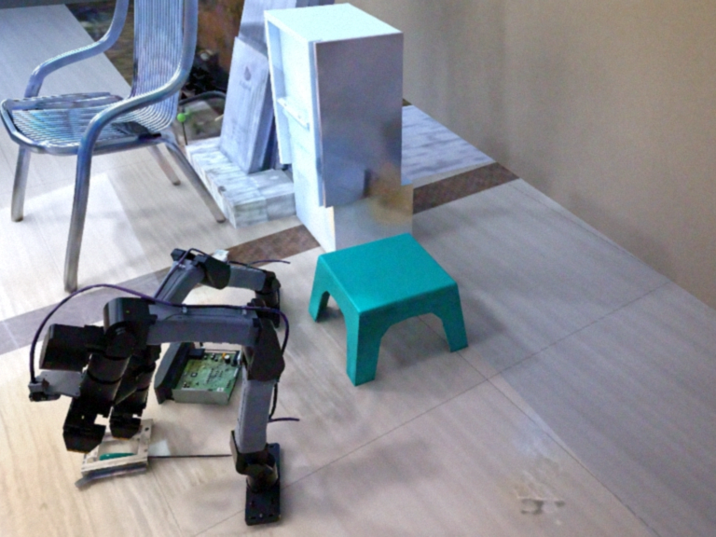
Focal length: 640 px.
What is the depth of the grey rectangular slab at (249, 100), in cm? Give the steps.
Physical size: about 44.9 cm
Edges: (240, 168), (258, 45)
Size in pixels = sqrt((258 - 240)^2 + (168 - 45)^2) = 124 px
Depth = focal length * physical size / size in pixels = 640 * 44.9 / 124 = 231.7 cm
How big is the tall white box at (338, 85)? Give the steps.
Physical size: about 59.0 cm
Edges: (331, 4), (349, 202)
Size in pixels = sqrt((349 - 331)^2 + (202 - 4)^2) = 199 px
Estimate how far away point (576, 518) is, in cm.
137.0
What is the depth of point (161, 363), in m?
1.62
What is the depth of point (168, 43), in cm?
197.9
